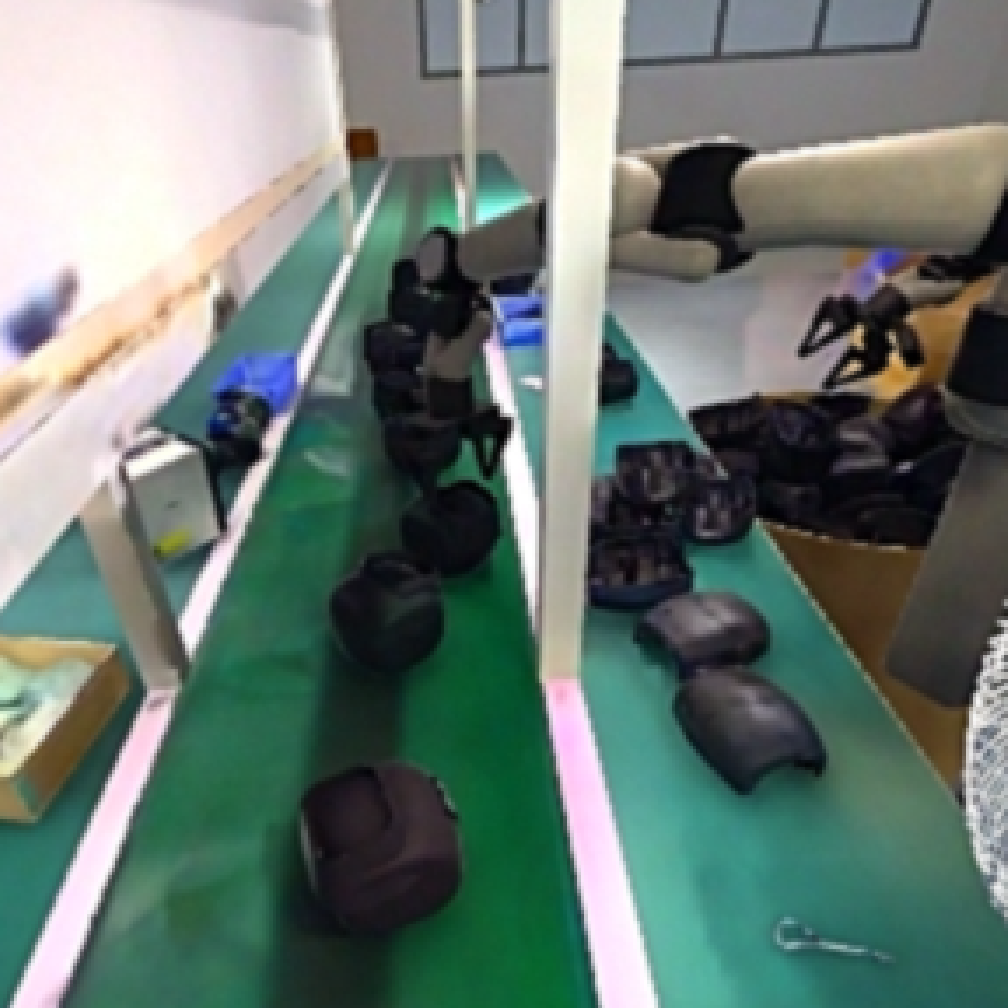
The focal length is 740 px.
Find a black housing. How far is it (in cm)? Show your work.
Location: (407, 852)
Edge pixels: (363, 763), (404, 927)
Span in pixels = √((404 − 363)² + (927 − 763)²) = 169 px
Real span ≈ 12.8 cm
Depth = focal length × real span / span in pixels = 740 × 12.8 / 169 = 56.0 cm
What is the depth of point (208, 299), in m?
0.947
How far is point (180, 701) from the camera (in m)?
0.808
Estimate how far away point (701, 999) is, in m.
0.525
